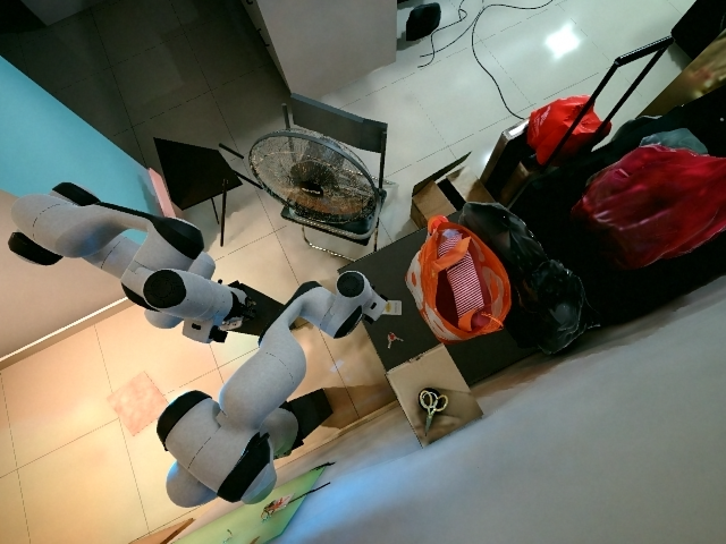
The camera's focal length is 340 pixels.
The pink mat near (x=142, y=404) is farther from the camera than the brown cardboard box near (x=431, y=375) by 106.8 cm.
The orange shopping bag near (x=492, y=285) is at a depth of 95.6 cm.
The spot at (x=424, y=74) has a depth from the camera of 228.8 cm.
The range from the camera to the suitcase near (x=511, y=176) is 162.8 cm.
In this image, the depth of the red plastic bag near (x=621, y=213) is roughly 84.3 cm.
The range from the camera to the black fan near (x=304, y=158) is 118.4 cm.
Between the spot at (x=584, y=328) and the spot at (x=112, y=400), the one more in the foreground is the spot at (x=584, y=328).
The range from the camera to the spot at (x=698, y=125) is 105.4 cm.
